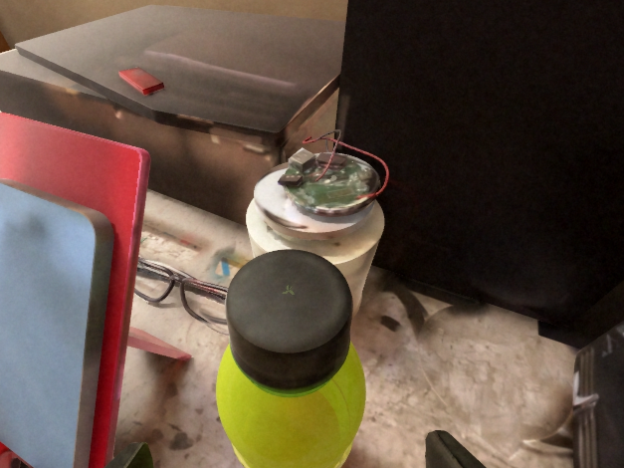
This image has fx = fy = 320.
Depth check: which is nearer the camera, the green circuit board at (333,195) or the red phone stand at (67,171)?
The red phone stand.

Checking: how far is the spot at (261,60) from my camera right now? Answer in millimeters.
360 mm.

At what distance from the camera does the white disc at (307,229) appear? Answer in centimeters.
18.8 cm.

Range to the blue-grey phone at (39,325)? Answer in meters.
0.130 m.

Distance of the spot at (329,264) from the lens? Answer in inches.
3.3 in.

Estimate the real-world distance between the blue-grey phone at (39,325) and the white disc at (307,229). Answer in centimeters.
13.8 cm.

